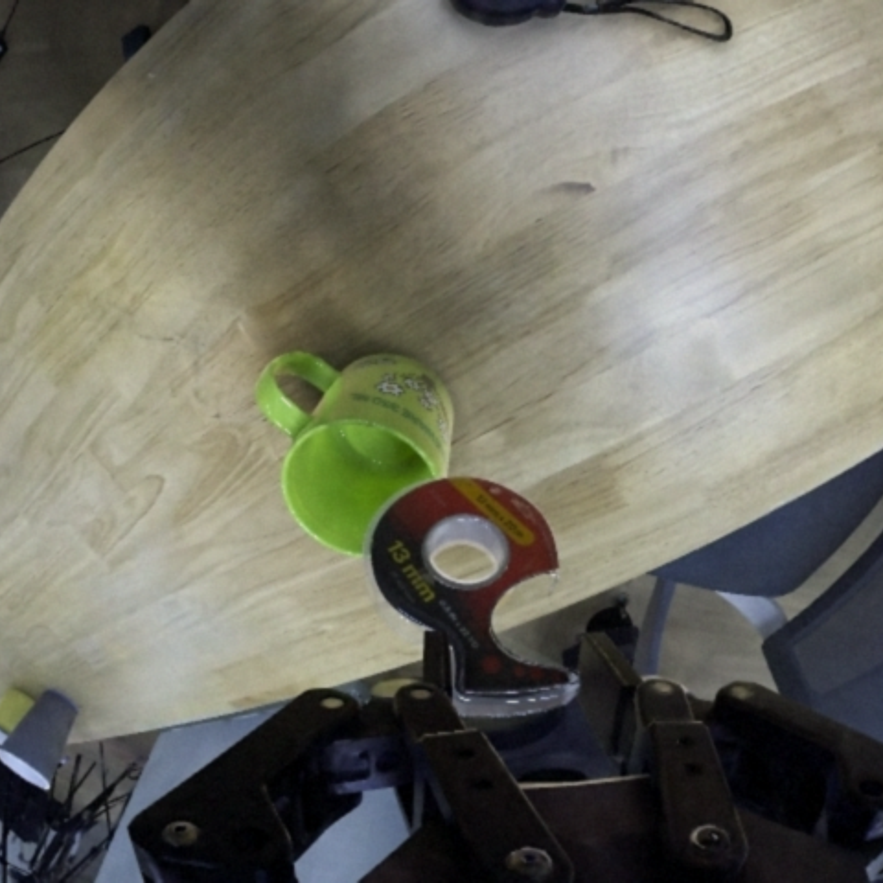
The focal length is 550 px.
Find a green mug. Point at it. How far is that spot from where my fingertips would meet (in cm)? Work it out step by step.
Where the fingertips would meet: at (513, 660), depth ≈ 15.7 cm
Green mug: at (383, 411), depth ≈ 27.0 cm
Forward = object depth - fingertip depth = 27.0 - 15.7 = 11.3 cm
Right of the fingertips ≈ -4.8 cm
Down from the fingertips ≈ -8.1 cm
Distance = sqrt(forward^2 + right^2 + down^2) = sqrt(11.3^2 + (-4.8)^2 + (-8.1)^2) = 14.7 cm
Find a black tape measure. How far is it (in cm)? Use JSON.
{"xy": [547, 8], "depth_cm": 21.3}
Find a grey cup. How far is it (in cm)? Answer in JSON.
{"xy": [50, 733], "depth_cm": 56.5}
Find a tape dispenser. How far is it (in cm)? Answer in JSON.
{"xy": [427, 600], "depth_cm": 16.8}
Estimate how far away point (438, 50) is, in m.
0.252
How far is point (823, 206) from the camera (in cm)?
26.4
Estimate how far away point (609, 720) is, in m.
0.122
